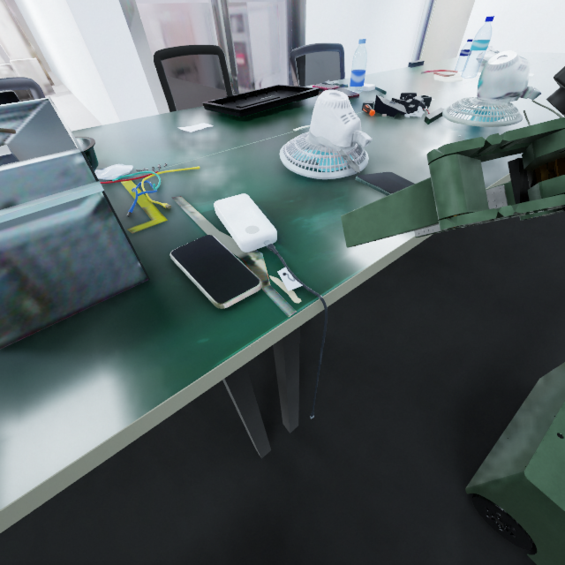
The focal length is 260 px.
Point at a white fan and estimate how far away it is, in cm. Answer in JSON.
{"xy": [327, 124], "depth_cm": 56.0}
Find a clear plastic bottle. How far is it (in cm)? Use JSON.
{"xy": [468, 72], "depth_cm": 143.7}
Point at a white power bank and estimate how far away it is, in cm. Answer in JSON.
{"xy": [246, 231], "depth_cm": 41.3}
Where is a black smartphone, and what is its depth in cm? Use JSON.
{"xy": [233, 287], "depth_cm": 34.6}
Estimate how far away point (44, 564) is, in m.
0.69
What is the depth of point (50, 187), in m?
0.25
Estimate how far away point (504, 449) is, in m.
0.70
